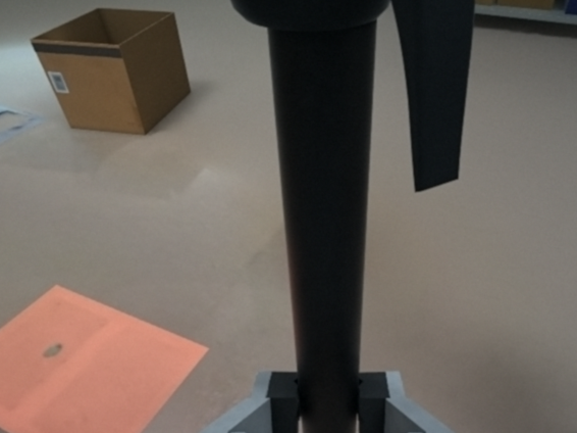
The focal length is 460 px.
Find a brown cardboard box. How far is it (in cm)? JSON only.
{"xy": [117, 77], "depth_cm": 147.4}
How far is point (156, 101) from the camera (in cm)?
164.1
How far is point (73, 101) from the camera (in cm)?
156.5
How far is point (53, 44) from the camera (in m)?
1.442
